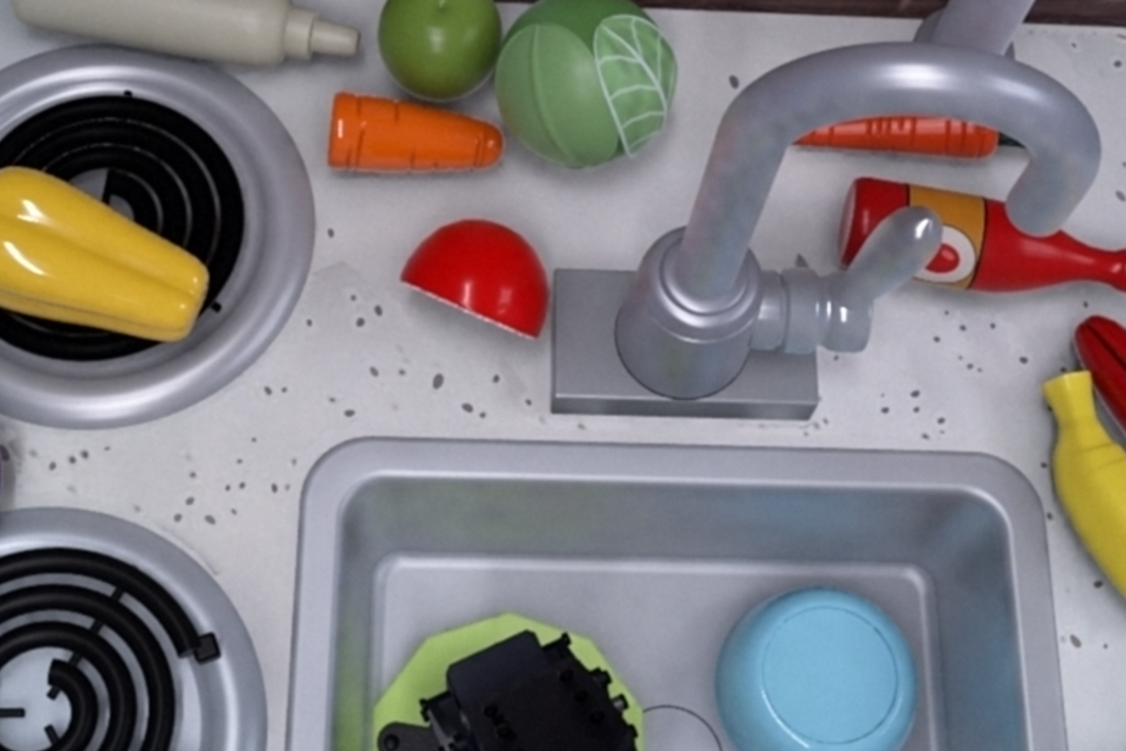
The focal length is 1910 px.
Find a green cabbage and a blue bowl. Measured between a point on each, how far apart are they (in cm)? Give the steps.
Green cabbage: pixel (573, 97), depth ≈ 66.1 cm
Blue bowl: pixel (790, 676), depth ≈ 68.3 cm
Gap across the image ≈ 22.0 cm
Depth gap = 68.3 - 66.1 = 2.2 cm
Total distance = √(gap across the image² + depth gap²) = √(22.0² + 2.2²) = 22.1 cm
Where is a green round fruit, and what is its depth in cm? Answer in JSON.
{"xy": [429, 62], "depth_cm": 68.6}
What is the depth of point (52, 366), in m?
0.67
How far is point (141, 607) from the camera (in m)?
0.64
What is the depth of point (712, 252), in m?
0.58
